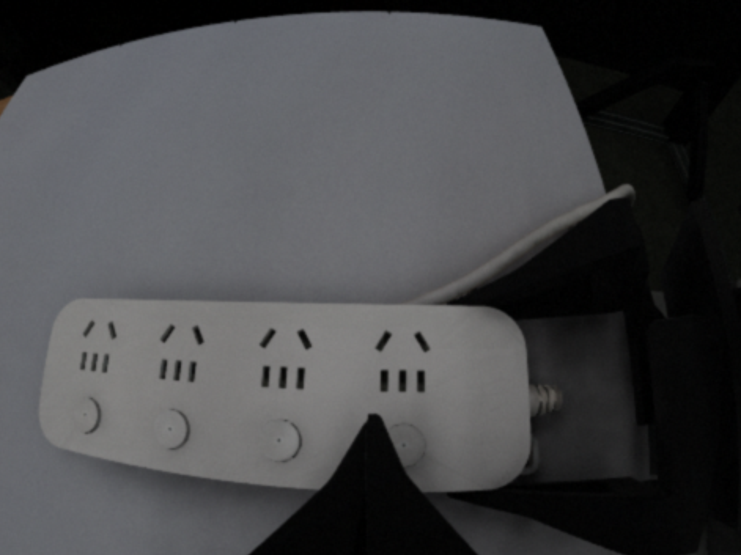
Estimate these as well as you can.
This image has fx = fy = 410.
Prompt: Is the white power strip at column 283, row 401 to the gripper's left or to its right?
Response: left

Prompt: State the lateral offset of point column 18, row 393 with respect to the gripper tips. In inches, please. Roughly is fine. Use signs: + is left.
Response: +8

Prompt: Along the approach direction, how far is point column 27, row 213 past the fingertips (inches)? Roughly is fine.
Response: 5

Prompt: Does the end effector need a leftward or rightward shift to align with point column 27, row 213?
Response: left

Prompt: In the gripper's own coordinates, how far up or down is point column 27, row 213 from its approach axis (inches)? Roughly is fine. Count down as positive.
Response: -2

